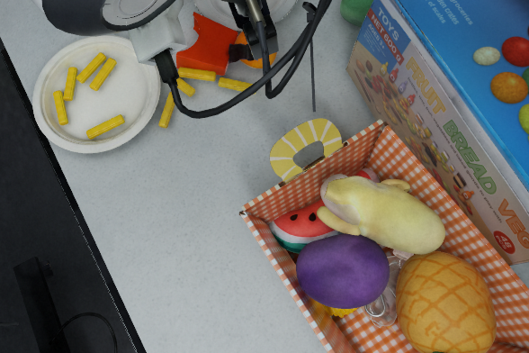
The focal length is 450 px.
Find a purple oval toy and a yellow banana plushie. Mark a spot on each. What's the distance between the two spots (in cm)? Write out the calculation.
Purple oval toy: pixel (356, 266), depth ≈ 42.0 cm
Yellow banana plushie: pixel (404, 216), depth ≈ 43.4 cm
Offset in the image plane ≈ 6.6 cm
Depth offset = 43.4 − 42.0 = 1.4 cm
Straight-line distance = √(offset in the image plane² + depth offset²) = √(6.6² + 1.4²) = 6.7 cm
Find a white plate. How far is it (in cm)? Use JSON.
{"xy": [122, 85], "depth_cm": 63.6}
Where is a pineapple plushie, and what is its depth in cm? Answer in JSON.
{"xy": [443, 312], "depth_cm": 40.1}
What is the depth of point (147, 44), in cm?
35.7
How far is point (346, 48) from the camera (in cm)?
62.0
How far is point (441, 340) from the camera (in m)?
0.399
